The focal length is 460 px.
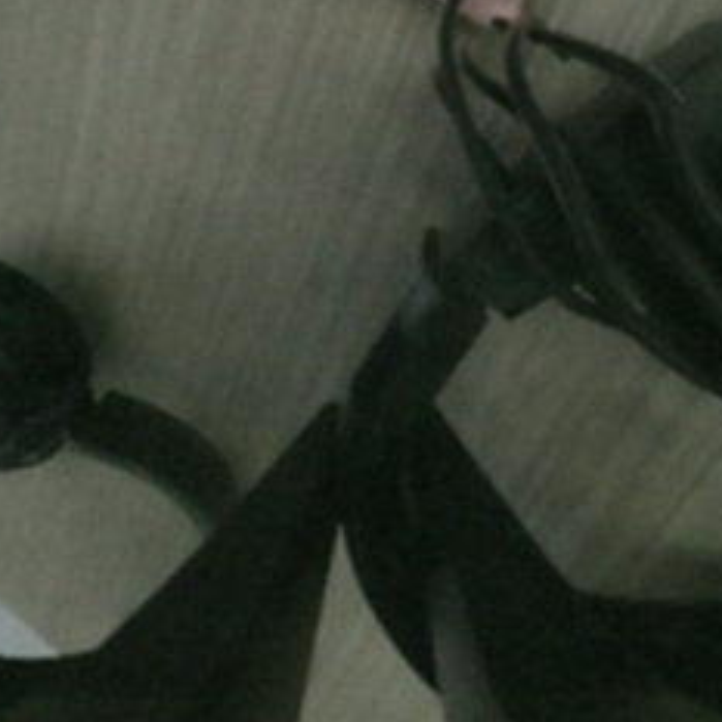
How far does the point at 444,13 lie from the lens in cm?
5.8

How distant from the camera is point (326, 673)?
9.20 inches

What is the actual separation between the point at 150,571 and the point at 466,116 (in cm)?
24.9

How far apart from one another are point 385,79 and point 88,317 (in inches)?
6.20

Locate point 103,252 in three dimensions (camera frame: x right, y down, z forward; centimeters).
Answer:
(-9.9, -4.9, 18.3)

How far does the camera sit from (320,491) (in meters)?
0.083

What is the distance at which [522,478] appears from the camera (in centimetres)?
15.8

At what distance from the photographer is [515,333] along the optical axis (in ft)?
0.446

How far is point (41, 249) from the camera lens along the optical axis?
0.195 meters

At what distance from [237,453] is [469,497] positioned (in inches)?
5.50

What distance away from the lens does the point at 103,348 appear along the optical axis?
20.5 cm

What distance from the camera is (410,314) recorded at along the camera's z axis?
0.225ft

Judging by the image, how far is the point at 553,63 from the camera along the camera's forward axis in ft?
0.313

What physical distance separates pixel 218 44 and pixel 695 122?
139 mm

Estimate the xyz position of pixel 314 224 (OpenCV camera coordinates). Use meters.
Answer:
(-0.015, -0.048, 0.143)

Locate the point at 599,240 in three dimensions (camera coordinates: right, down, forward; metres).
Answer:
(0.028, -0.015, 0.049)
